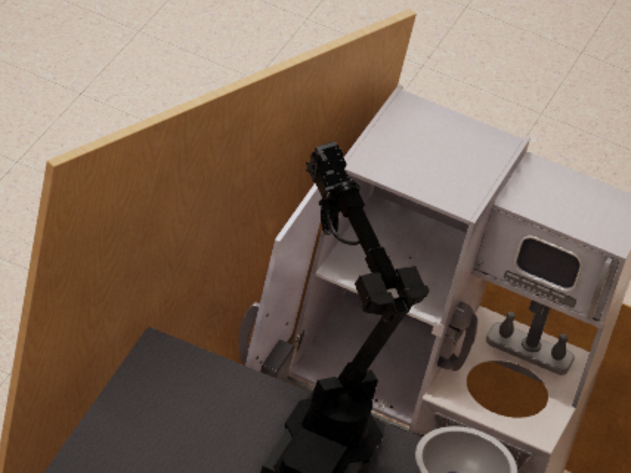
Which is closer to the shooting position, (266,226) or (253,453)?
(253,453)

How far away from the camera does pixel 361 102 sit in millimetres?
4844

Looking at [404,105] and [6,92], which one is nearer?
[404,105]

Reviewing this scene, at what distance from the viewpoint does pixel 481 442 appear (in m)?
4.49

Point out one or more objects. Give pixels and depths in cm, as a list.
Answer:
- microwave door (541, 250): 473.5 cm
- gray toy phone handset (454, 361): 484.8 cm
- fridge door (287, 256): 458.9 cm

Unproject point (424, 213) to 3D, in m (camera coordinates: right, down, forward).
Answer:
(0.201, -0.042, 4.993)

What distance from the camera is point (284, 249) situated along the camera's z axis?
14.895 feet

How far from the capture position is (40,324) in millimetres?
4506

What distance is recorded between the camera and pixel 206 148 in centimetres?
456.1

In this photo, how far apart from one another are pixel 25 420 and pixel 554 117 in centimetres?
213.5

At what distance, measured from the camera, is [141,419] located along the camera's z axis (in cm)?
446.4

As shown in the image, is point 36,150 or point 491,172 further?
point 36,150

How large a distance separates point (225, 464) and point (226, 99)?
1.990ft

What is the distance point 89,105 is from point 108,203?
5.481 ft

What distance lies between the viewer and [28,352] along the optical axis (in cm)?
452.9

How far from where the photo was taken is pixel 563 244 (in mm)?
4705

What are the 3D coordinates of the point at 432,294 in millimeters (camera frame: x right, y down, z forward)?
(207, 103, 4821)

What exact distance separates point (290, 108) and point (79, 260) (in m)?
0.48
